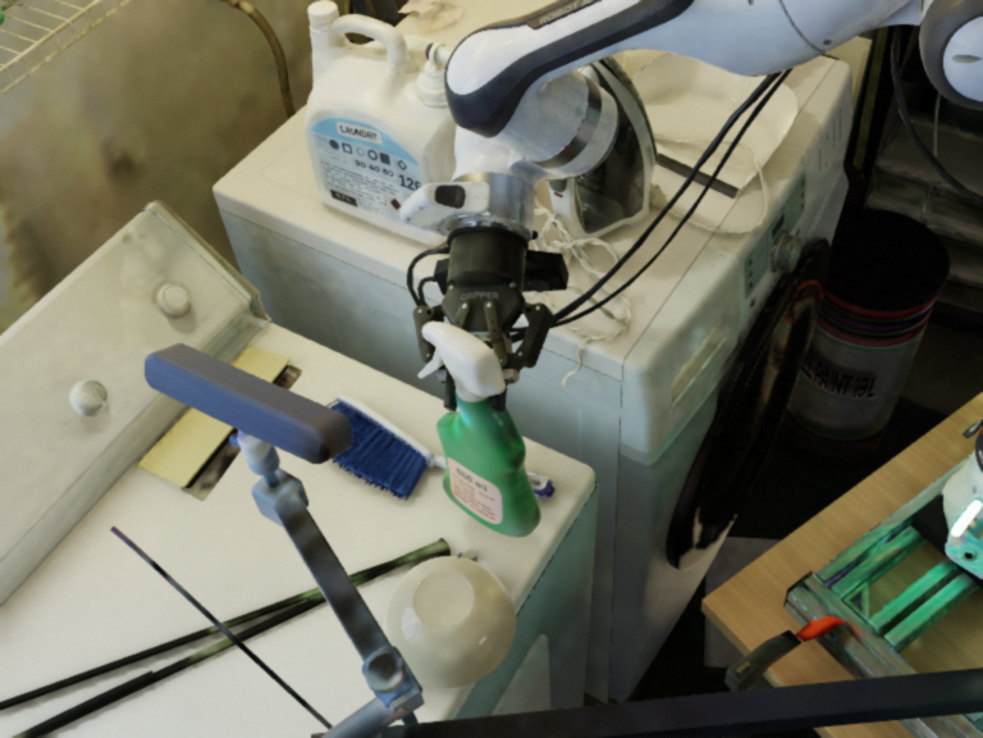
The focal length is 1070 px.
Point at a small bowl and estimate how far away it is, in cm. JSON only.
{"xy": [442, 634], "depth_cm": 104.8}
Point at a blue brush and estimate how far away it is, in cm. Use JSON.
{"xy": [375, 454], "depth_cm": 124.6}
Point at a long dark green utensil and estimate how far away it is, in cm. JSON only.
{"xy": [44, 729], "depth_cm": 107.4}
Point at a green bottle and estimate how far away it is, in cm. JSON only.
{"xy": [474, 484], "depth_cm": 110.9}
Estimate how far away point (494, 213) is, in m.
1.028
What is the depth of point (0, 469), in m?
1.180
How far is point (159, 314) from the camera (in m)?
1.320
